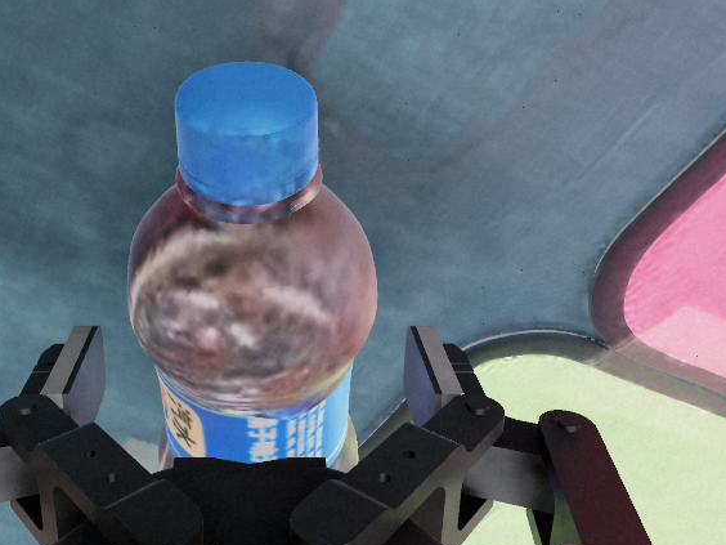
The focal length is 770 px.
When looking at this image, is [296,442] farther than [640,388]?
No

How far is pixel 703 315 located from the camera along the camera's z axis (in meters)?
0.249

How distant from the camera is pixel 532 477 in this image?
17.4 cm

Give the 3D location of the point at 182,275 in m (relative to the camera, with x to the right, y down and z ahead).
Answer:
(-0.039, 0.000, 0.160)

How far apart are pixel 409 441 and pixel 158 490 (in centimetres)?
5.0

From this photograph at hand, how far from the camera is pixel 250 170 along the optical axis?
14.6cm

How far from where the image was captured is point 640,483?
31.9 cm

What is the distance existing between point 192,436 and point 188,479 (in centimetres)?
4.7

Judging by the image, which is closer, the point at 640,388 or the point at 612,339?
the point at 612,339

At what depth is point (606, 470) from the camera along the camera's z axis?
0.527ft

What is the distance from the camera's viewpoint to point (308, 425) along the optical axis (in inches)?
7.59

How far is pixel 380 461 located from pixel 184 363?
48 millimetres

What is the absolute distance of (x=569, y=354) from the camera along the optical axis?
0.259 metres

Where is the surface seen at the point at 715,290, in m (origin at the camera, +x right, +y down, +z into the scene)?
(0.102, 0.005, 0.242)

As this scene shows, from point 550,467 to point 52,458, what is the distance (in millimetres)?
98

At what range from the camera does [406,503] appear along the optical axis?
0.141 metres

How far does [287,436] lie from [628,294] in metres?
0.114

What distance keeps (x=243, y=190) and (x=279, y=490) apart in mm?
58

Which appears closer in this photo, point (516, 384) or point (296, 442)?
point (296, 442)

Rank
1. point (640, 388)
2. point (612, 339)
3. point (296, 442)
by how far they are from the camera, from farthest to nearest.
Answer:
point (640, 388) → point (612, 339) → point (296, 442)

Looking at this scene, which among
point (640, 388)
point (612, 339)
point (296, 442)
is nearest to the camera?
point (296, 442)

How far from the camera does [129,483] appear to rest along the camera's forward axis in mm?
138

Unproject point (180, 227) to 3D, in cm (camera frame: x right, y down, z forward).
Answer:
(-4.0, -1.0, 16.4)
